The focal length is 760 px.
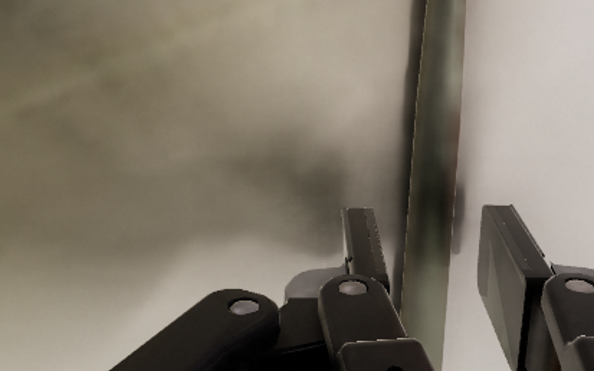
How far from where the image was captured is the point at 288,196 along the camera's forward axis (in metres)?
0.185

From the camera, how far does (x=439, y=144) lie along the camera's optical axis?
0.173 metres

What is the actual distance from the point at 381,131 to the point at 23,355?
111 millimetres

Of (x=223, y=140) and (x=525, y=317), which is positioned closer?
(x=525, y=317)

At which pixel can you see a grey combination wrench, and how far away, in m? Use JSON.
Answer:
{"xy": [429, 299], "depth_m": 0.187}

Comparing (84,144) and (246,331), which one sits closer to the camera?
(246,331)

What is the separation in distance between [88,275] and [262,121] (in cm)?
6.0

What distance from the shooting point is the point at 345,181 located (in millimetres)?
183

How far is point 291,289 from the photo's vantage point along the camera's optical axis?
0.462ft

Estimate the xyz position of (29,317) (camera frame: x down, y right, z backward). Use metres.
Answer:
(0.034, -0.069, -0.198)

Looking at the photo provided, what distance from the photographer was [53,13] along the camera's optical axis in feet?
0.558

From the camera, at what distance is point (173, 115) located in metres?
0.178

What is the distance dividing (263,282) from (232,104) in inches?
1.85

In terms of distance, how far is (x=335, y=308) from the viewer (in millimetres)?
123

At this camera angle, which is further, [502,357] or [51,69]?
[502,357]

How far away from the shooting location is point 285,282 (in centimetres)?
19.3

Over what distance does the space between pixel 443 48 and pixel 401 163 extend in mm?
31

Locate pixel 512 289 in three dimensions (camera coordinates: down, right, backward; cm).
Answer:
(2.0, 4.1, -14.6)
